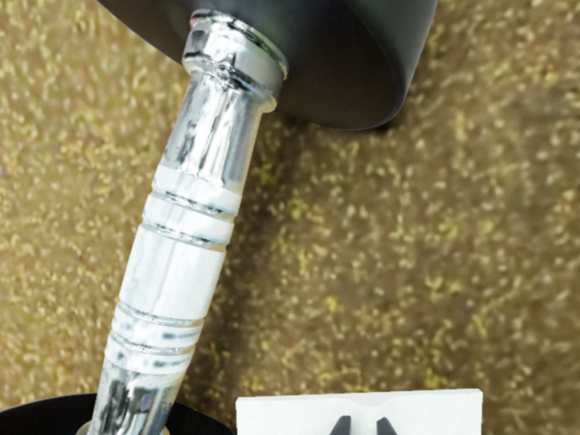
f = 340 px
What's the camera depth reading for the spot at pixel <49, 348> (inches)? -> 8.2 in
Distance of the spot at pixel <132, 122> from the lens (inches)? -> 8.2 in
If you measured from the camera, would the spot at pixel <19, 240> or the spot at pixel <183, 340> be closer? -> the spot at pixel <183, 340>
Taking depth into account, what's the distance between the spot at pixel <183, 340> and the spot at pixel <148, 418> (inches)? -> 1.2 in
